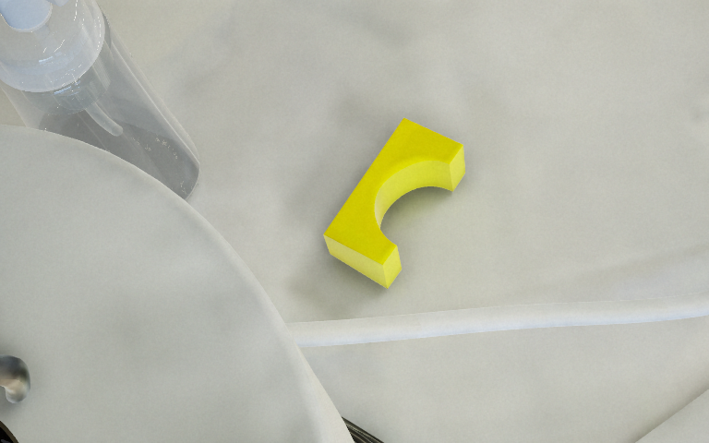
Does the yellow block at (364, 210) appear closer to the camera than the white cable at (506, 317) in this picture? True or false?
false
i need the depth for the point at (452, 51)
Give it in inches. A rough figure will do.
Somewhere near 24 in.
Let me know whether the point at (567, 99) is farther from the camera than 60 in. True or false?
false
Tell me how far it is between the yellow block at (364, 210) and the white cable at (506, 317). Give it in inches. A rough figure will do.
~4 in
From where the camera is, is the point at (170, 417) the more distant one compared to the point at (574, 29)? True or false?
false
